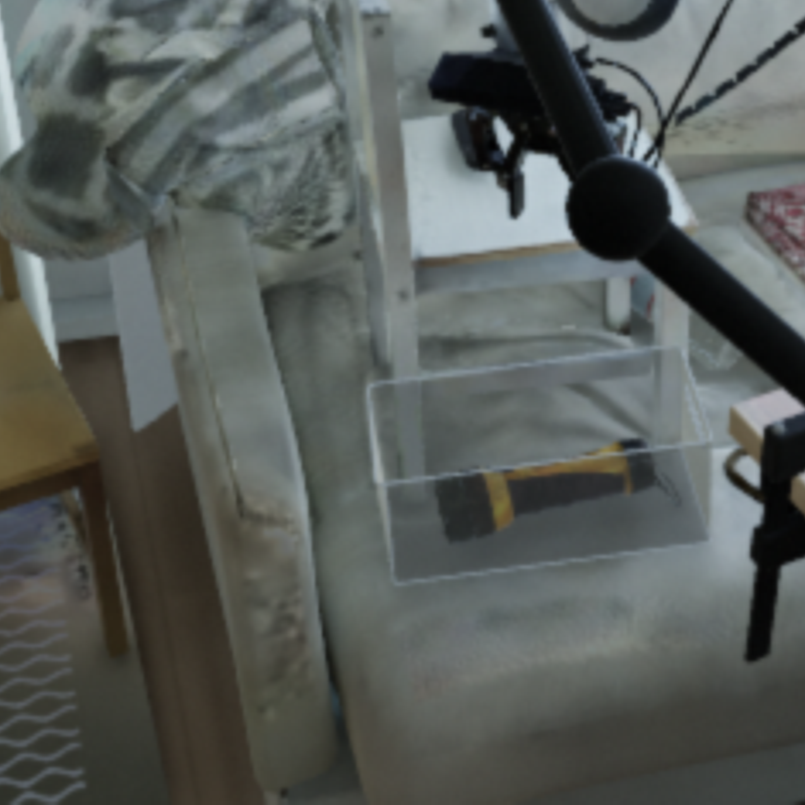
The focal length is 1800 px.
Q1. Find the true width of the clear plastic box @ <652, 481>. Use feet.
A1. Around 0.6 ft across.

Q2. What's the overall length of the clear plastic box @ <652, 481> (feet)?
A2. It's about 1.0 ft long.

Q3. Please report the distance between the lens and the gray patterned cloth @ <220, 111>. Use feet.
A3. I'd say 6.0 ft.

